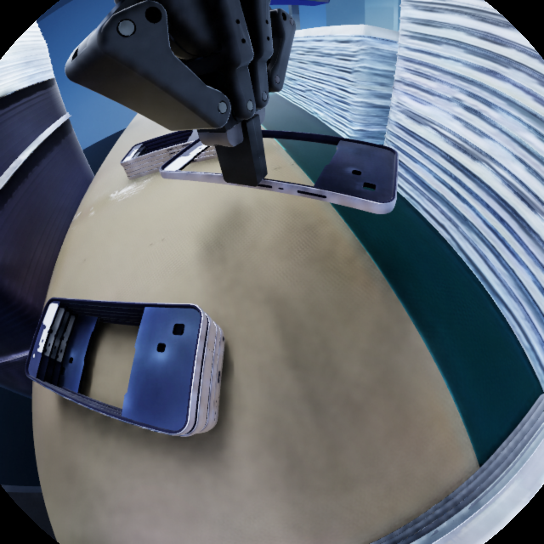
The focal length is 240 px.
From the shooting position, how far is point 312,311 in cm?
17.2

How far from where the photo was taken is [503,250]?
0.14 metres

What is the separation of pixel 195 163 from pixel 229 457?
0.36m

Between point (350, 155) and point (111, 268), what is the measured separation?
0.818ft

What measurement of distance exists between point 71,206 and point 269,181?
1.319ft

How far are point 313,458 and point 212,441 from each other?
0.213ft

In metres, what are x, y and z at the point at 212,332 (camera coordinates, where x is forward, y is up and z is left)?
(0.134, -0.036, 0.035)

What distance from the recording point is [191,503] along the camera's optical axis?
0.313 feet

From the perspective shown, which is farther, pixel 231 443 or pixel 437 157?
pixel 437 157

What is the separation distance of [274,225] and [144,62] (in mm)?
194

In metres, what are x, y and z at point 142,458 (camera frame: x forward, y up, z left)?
(0.113, -0.131, 0.091)

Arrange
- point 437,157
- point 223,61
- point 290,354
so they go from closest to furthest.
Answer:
point 223,61, point 290,354, point 437,157

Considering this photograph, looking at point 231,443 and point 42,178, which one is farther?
point 42,178

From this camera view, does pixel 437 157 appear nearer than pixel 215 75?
No

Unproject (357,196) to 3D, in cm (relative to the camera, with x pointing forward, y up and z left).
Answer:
(10.7, 3.7, -4.2)

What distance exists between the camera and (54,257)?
0.794 feet

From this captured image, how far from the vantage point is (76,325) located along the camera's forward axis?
16.4 centimetres

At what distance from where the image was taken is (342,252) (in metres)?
0.20

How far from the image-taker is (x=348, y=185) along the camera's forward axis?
0.380 ft

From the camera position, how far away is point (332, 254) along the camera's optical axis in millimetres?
201

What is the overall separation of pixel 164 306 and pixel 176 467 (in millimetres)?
111

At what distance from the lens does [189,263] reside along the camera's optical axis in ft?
0.69

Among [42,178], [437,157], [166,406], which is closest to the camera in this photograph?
[166,406]
